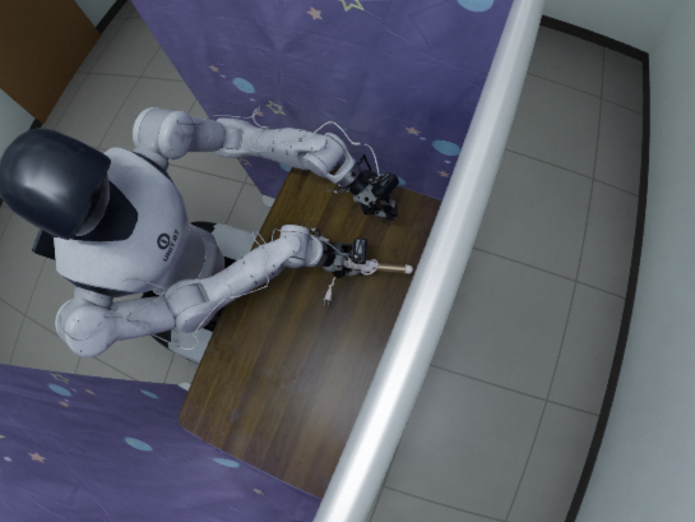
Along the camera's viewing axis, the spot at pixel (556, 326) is 1.9 m out.
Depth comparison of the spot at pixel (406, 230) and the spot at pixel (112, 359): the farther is the spot at pixel (112, 359).
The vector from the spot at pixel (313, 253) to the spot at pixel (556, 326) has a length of 1.3 m.
